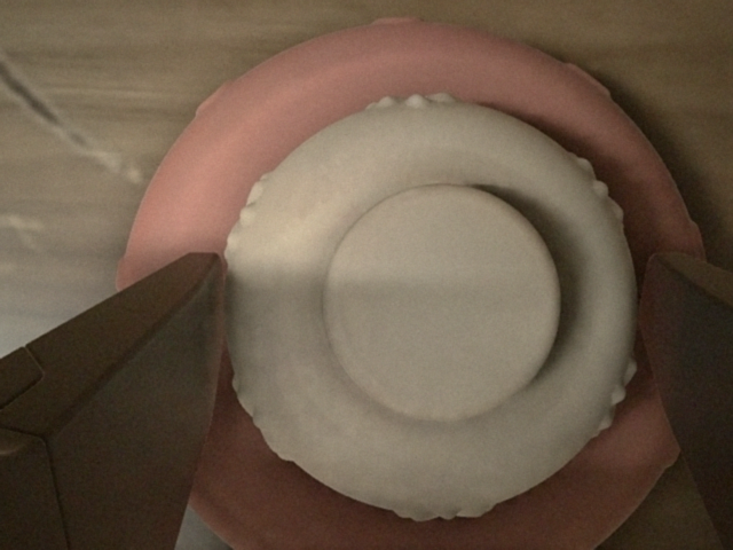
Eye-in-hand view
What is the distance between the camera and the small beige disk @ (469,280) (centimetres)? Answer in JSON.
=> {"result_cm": 9.2}
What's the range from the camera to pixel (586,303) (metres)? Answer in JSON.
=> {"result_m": 0.101}
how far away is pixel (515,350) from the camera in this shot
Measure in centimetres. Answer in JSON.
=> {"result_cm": 9.2}
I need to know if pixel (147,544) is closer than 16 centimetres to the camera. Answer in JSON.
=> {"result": true}
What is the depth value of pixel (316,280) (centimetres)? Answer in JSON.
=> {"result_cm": 10.0}
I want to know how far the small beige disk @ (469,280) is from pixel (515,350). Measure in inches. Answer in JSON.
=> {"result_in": 0.4}
